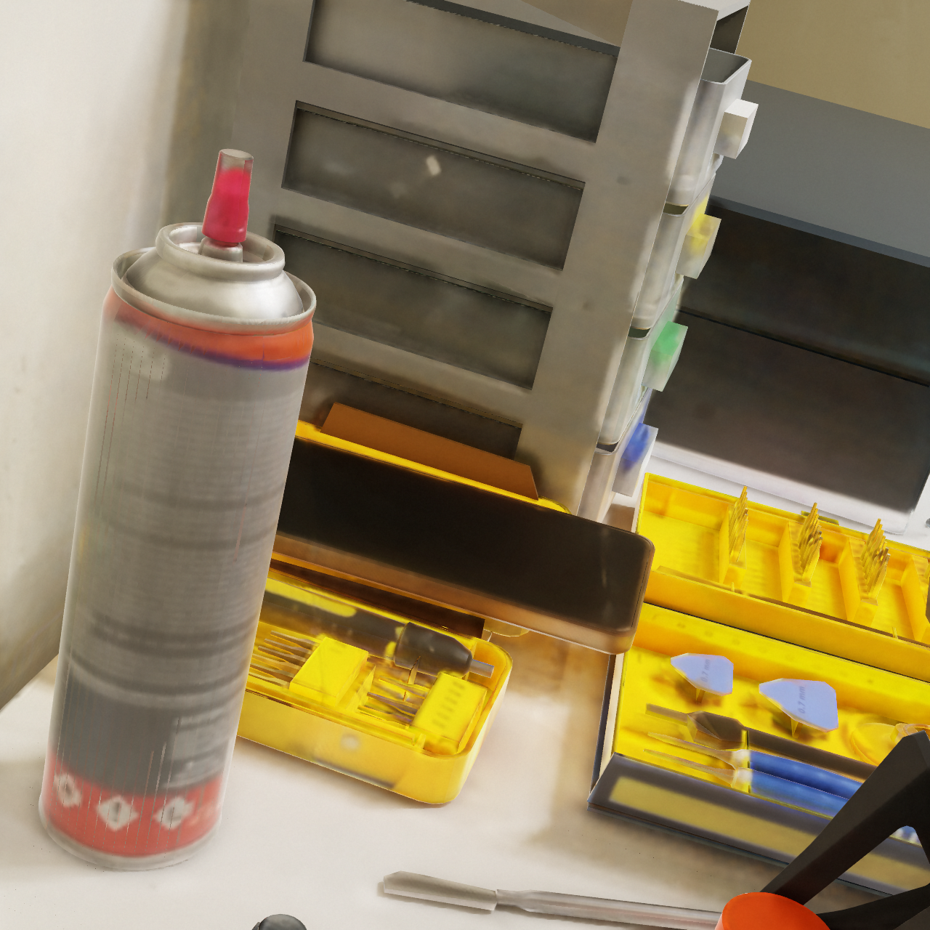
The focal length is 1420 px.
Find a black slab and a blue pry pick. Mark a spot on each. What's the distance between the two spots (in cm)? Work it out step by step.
Black slab: pixel (441, 551), depth: about 55.4 cm
Blue pry pick: pixel (799, 696), depth: about 54.7 cm
Difference across the image: about 14.9 cm
Depth difference = 55.4 - 54.7 = 0.7 cm
Total distance = sqrt(difference across the image^2 + depth difference^2) = sqrt(14.9^2 + 0.7^2) = 14.9 cm
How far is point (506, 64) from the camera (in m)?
0.575
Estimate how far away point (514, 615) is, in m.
0.532
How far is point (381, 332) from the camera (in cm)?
62.9
